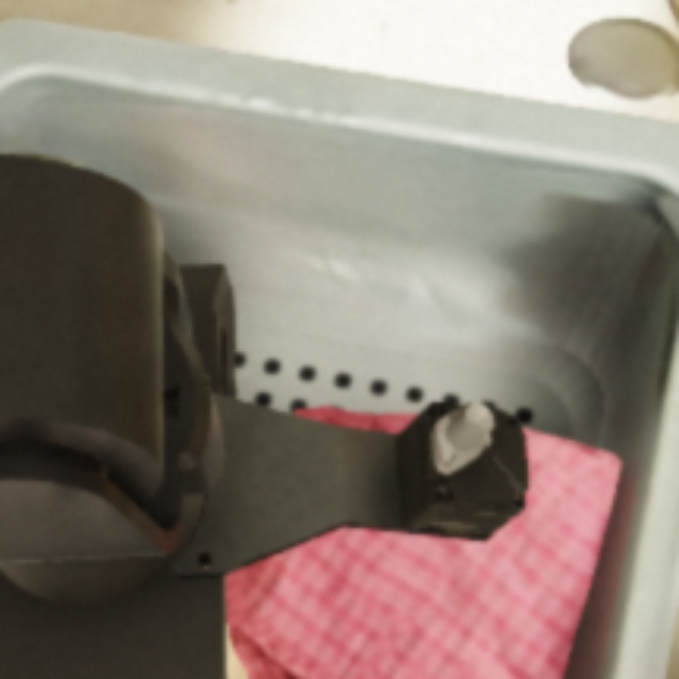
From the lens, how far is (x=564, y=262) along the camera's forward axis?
1.961 ft

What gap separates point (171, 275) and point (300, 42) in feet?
0.605

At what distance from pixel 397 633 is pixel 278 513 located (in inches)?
5.00

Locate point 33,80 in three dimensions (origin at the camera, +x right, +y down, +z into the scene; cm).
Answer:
(-9.5, -8.0, 58.9)

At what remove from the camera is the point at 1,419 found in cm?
35.6

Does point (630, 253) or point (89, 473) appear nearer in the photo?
point (89, 473)

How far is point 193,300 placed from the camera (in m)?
0.505

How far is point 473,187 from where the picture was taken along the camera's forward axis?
0.579 m

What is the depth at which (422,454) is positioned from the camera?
0.455 metres

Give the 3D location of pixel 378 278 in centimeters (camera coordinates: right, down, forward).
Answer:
(1.3, -2.0, 62.6)

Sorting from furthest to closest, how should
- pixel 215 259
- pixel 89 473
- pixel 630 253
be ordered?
pixel 215 259 → pixel 630 253 → pixel 89 473

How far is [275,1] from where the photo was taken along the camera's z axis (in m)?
0.603

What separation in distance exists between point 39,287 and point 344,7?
0.257 m

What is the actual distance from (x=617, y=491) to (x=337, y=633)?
0.095m

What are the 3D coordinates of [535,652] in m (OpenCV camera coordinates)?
(0.058, 0.092, 0.564)

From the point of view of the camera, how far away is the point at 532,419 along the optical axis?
63.1cm

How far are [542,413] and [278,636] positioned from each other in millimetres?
121

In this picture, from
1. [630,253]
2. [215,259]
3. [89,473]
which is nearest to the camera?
[89,473]

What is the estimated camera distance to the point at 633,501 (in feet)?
1.715

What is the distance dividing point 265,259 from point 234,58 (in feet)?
0.244

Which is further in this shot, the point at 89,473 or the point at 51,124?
the point at 51,124

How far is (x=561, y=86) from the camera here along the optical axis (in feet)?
1.917

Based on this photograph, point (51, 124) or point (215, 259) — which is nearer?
point (51, 124)
